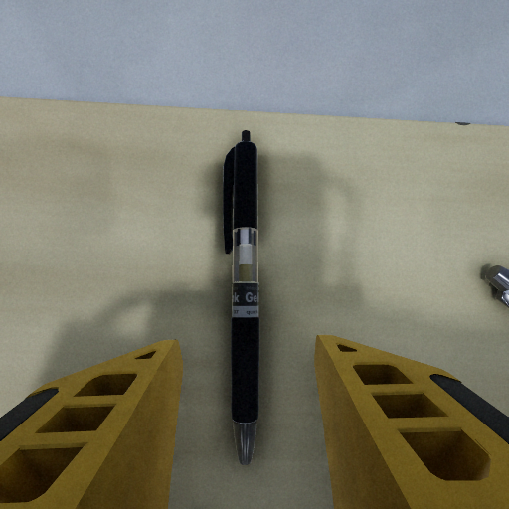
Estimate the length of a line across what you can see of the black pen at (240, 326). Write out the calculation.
True span ≈ 13.9 cm
Edges: (239, 142), (242, 465)
Apparent span = √((242 - 239)² + (465 - 142)²) = 323 px
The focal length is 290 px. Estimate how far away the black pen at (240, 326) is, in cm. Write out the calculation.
Depth = focal length · true span / apparent span = 290 · 13.9 / 323 = 12.5 cm
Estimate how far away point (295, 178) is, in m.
0.146
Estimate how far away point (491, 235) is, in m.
0.144
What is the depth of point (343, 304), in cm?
13.6
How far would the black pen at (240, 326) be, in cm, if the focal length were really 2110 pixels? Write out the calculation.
Depth = focal length · true span / apparent span = 2110 · 13.9 / 323 = 90.8 cm
